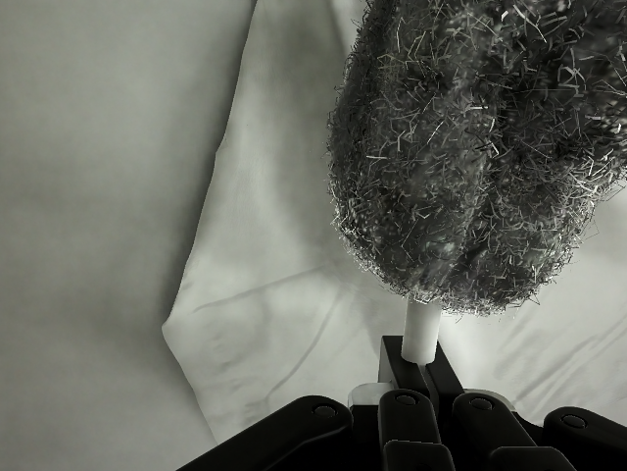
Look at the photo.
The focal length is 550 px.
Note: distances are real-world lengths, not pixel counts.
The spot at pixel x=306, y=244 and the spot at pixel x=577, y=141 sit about 0.12 m from each other.
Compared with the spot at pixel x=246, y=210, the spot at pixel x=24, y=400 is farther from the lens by 0.04 m.
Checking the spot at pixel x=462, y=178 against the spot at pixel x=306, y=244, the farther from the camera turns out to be the spot at pixel x=306, y=244.
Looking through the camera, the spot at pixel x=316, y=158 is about 0.20 m away.
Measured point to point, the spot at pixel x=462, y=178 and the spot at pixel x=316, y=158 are 0.10 m apart.
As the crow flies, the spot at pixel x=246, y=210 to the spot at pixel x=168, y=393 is 0.09 m.
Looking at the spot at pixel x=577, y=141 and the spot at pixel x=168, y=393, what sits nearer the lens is the spot at pixel x=577, y=141.
